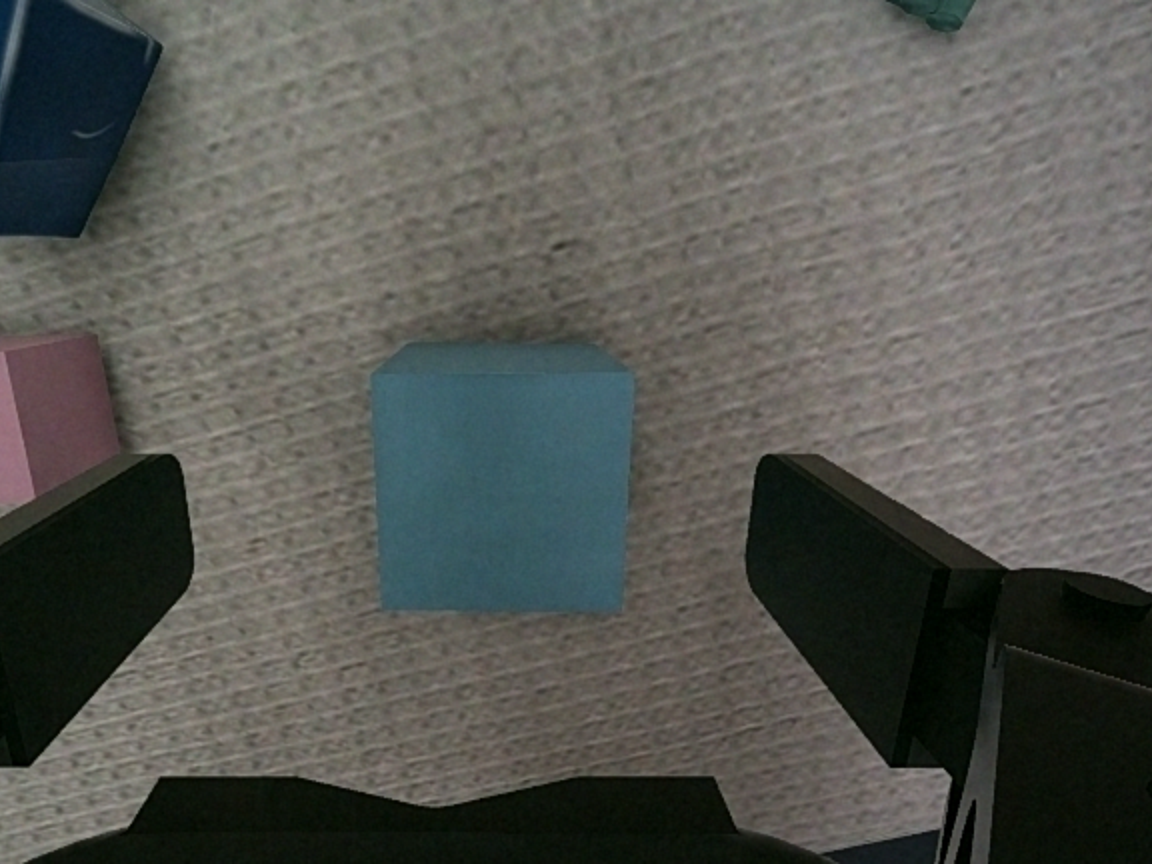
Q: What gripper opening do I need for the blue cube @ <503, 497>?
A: About 50 millimetres.
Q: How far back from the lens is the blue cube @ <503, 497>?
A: About 124 millimetres.
